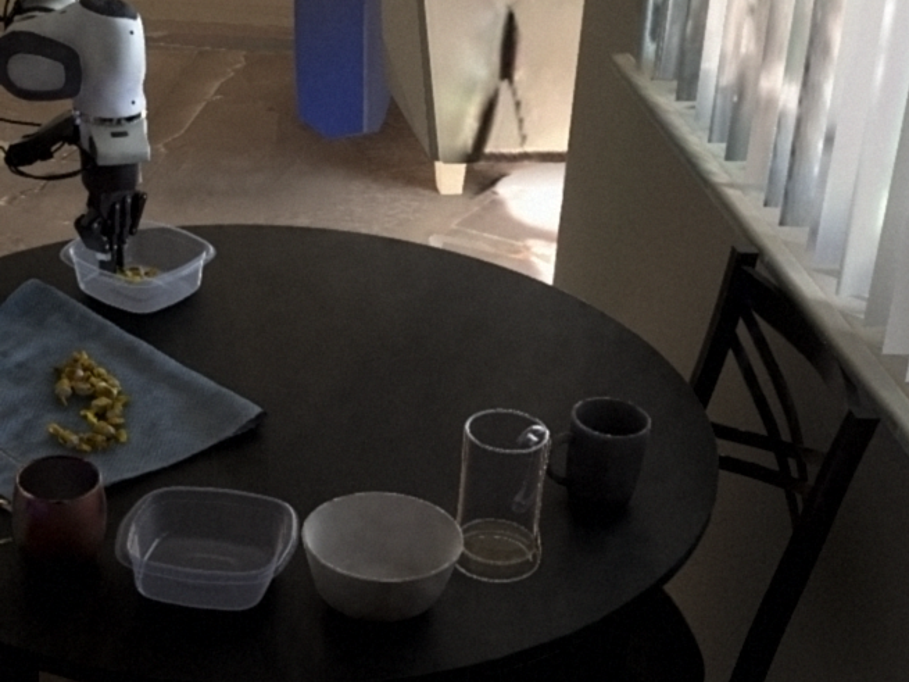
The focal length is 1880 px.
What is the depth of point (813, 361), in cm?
230.5
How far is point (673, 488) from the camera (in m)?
2.15
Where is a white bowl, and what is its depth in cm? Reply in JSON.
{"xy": [367, 550], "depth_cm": 194.2}
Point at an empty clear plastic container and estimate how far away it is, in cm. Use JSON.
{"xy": [238, 566], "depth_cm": 192.6}
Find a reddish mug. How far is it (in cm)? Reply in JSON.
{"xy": [63, 496], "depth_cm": 192.1}
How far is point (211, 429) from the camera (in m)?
2.14
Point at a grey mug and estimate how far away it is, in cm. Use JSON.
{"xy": [605, 474], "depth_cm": 204.5}
